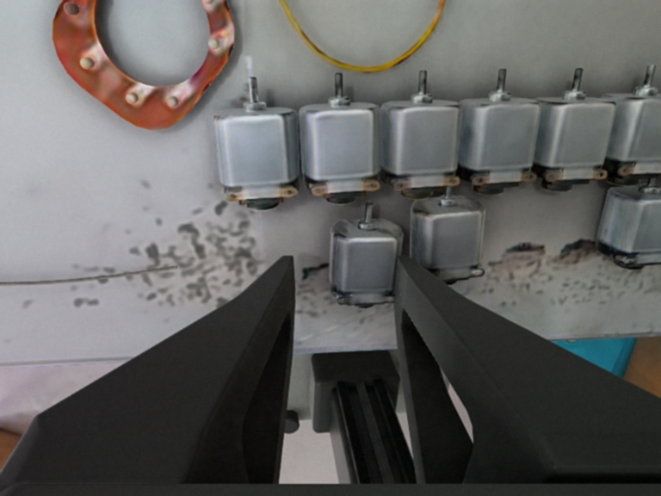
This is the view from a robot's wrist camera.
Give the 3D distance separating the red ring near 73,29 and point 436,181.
8.7 centimeters
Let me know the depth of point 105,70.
9.9 centimeters
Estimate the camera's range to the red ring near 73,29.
9.5 centimeters
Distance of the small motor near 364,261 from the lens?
11.4 centimeters
